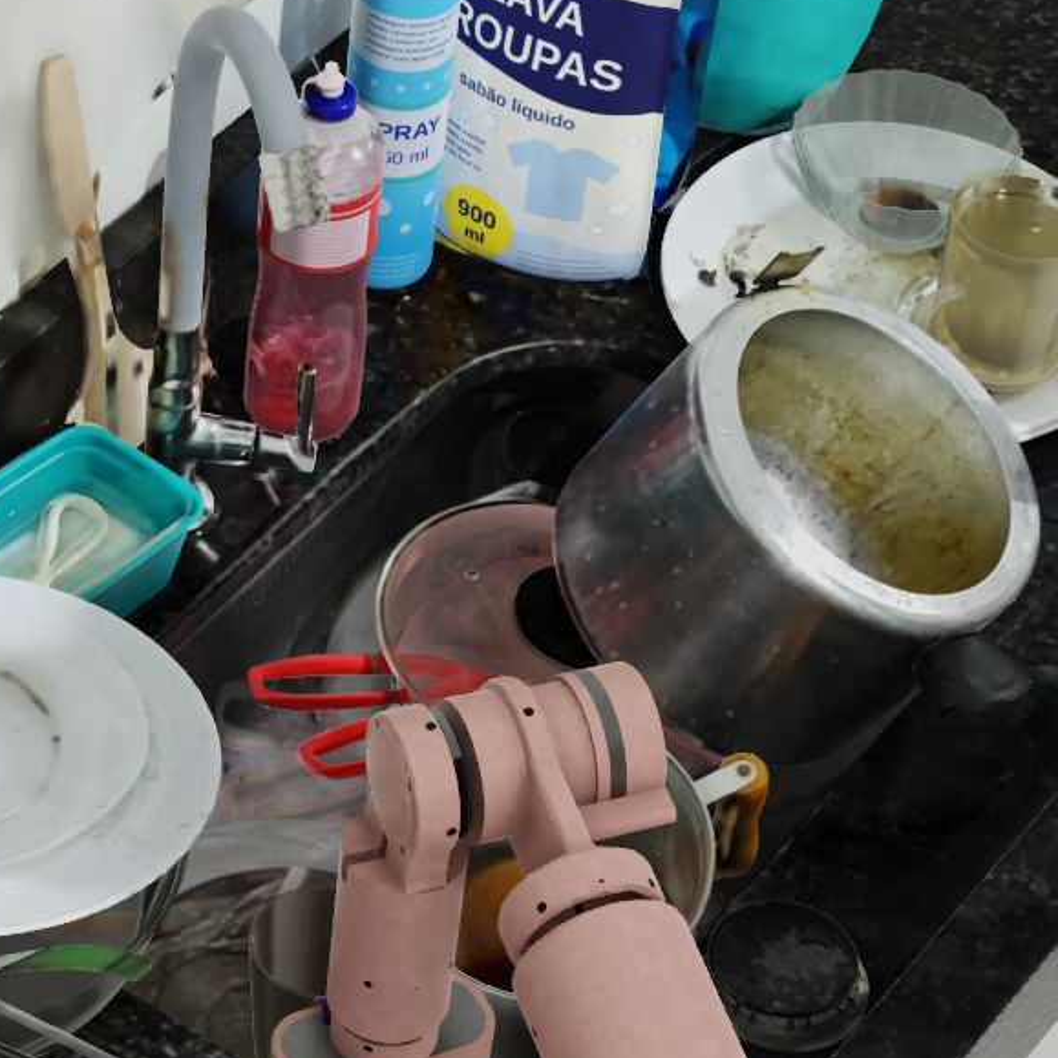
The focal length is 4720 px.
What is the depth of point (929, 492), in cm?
240.1
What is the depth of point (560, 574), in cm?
233.8
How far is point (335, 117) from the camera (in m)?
2.299
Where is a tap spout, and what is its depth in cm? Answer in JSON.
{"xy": [289, 211], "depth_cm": 208.0}
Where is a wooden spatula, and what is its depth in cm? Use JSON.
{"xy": [123, 393], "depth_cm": 239.0}
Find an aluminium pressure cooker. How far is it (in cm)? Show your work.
Pixel: (848, 574)
Opposite edges: (640, 396), (999, 704)
Apparent size = sqrt((999 - 640)^2 + (704 - 396)^2) = 473 px
Real size ≈ 22.9 cm
Depth = focal length * real size / apparent size = 4720 * 22.9 / 473 = 228.5 cm
